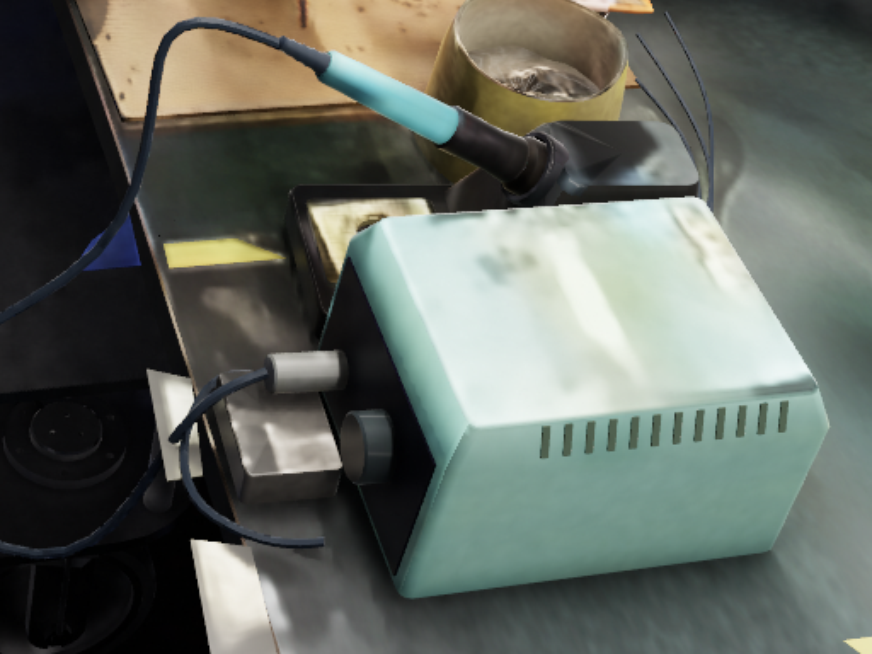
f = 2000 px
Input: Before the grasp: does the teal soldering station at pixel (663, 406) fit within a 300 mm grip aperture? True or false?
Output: True
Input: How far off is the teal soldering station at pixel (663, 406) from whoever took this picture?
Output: 734 mm
